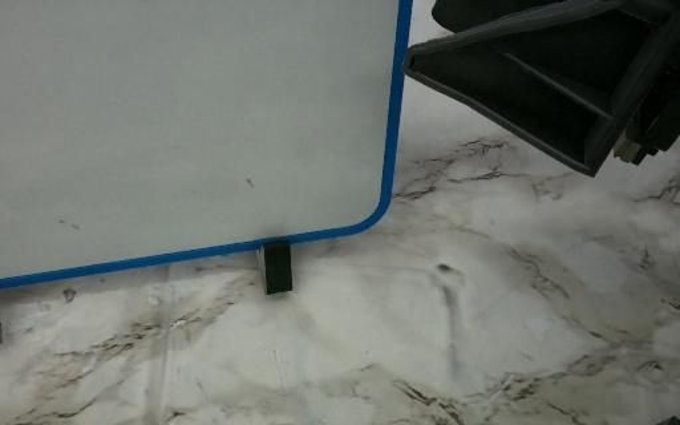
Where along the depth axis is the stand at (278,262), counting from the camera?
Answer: 40.3 centimetres.
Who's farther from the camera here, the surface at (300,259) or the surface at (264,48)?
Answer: The surface at (300,259).
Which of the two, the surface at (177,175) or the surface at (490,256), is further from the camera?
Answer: The surface at (490,256).
